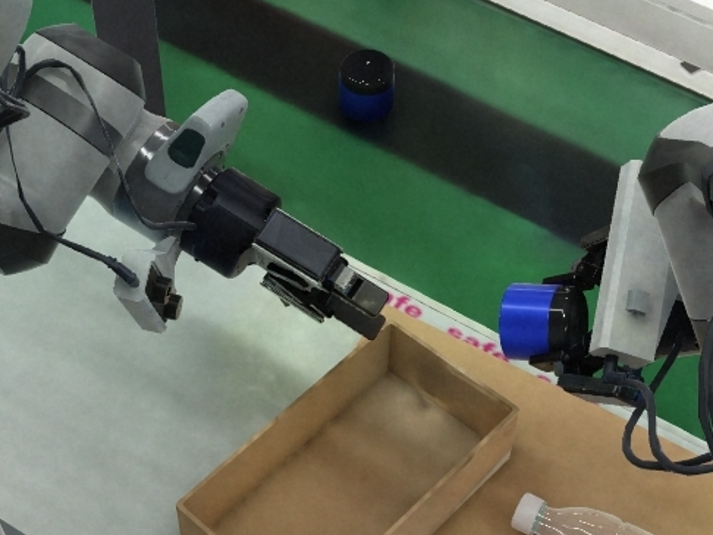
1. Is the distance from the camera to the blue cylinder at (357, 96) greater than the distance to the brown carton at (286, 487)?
yes
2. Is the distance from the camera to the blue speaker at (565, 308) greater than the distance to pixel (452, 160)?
no
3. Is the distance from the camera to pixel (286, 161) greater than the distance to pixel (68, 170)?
yes
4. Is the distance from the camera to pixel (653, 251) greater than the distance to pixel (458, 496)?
no
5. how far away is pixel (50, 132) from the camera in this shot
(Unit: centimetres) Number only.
101.5
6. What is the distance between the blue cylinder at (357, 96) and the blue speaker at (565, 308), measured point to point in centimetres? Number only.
53.4
